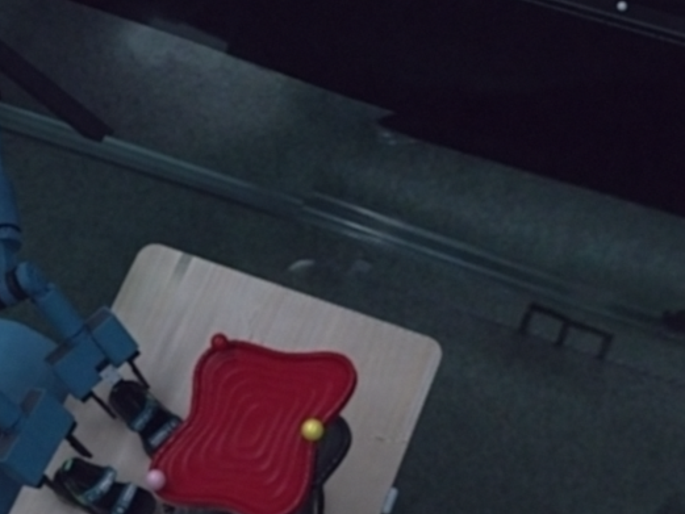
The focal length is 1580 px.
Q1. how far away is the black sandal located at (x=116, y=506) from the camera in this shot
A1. 2.65 m

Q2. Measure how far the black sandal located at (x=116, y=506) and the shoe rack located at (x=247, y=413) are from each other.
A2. 0.39 m

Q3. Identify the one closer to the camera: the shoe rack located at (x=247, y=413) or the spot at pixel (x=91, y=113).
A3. the shoe rack located at (x=247, y=413)

